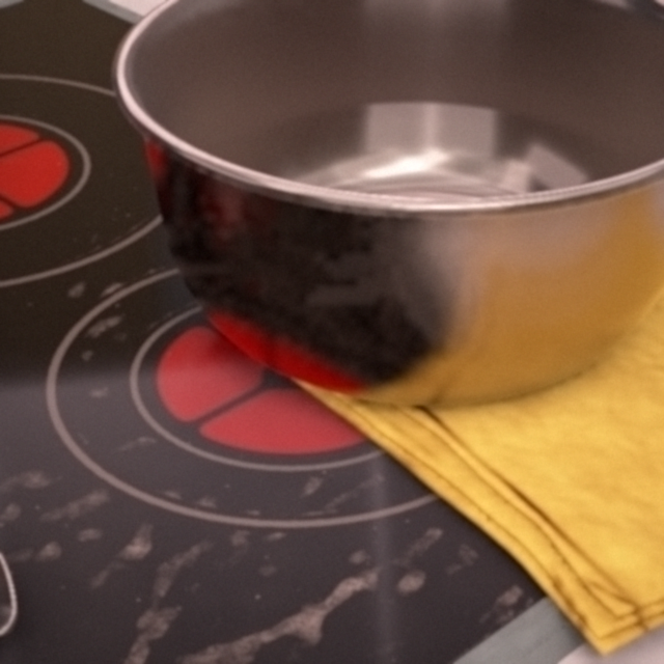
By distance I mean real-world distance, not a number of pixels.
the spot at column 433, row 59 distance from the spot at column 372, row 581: 13.7 centimeters.
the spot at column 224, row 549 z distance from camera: 29.2 centimeters.
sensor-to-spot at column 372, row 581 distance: 28.5 centimeters.
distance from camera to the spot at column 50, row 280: 36.6 centimeters.
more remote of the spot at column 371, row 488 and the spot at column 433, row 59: The spot at column 433, row 59.
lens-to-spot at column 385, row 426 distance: 31.3 centimeters.
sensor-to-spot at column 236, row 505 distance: 30.2 centimeters.
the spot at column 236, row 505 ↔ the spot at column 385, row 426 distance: 3.2 centimeters.
